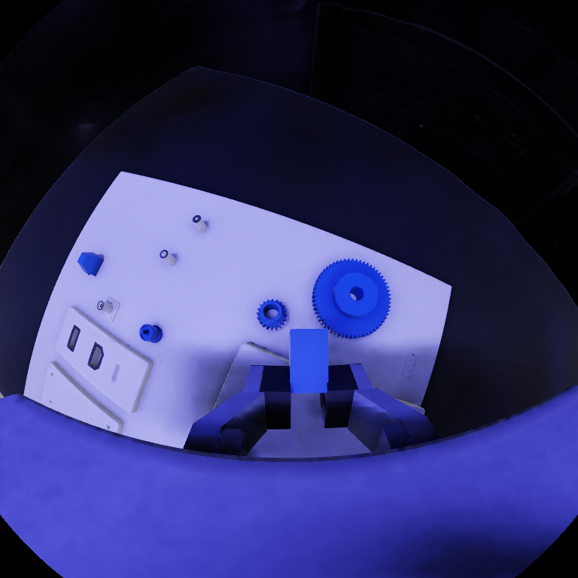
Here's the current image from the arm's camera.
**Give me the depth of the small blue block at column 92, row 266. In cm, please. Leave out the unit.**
19.1

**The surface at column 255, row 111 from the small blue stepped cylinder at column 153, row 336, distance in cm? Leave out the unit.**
28.7

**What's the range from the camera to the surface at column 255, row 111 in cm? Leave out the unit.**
26.7

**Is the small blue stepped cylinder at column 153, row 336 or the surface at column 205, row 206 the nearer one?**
small blue stepped cylinder at column 153, row 336

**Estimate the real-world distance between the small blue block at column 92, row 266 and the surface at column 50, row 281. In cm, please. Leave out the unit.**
9.7

